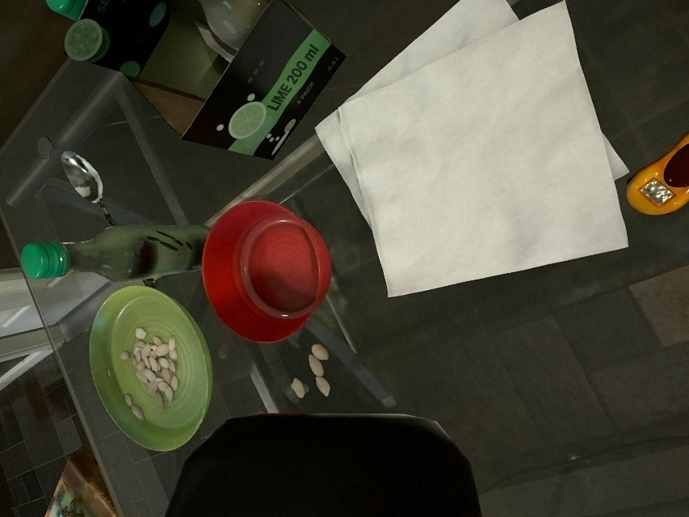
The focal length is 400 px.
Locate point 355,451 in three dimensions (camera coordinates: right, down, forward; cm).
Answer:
(0.2, 3.5, 7.2)

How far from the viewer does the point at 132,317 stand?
45.7cm

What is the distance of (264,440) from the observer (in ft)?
0.240

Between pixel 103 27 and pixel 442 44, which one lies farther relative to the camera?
pixel 442 44

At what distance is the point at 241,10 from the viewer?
237 millimetres

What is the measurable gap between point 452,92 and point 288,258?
0.634 feet

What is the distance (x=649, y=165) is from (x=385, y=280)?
0.186 meters

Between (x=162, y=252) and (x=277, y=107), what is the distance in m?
0.156

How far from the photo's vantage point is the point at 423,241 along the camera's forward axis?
0.310 metres

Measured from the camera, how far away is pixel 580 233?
272 millimetres

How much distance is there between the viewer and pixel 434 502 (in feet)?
0.216

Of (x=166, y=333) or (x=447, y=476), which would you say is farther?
(x=166, y=333)

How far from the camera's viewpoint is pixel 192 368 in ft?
1.394

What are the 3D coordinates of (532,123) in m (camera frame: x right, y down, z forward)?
(0.128, -0.092, 0.277)

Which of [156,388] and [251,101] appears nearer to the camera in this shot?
[251,101]

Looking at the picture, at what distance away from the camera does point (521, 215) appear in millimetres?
286

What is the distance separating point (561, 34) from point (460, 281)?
178 millimetres
